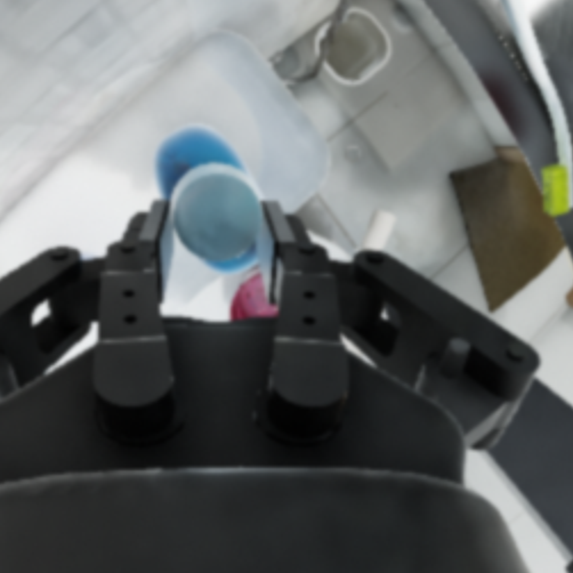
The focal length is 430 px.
Length of the straight line joining the spot at (571, 430) and the sprayer hose near (336, 19)?
[A] 105.1 cm [B] 68.9 cm
B
What's farther from the viewpoint: the spot at (535, 293) or the sprayer hose near (336, 19)?
[A] the spot at (535, 293) [B] the sprayer hose near (336, 19)
A
is the spot at (494, 151) nearer to camera compared to the spot at (238, 279)
[A] No [B] Yes
A
